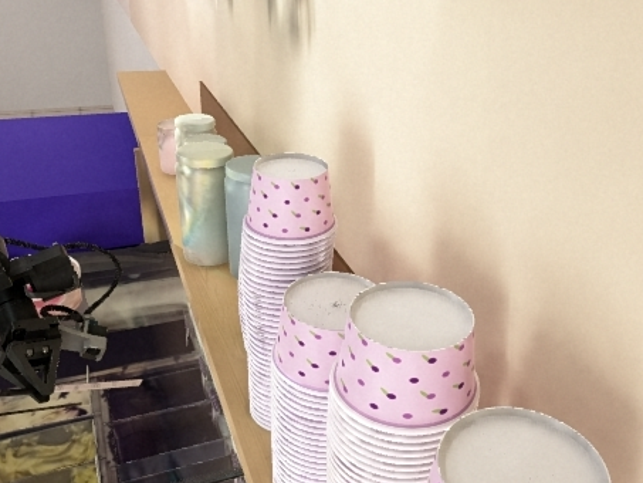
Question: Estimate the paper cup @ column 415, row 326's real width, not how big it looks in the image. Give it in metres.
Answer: about 0.098 metres

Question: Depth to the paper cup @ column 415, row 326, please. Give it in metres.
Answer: about 0.485 metres

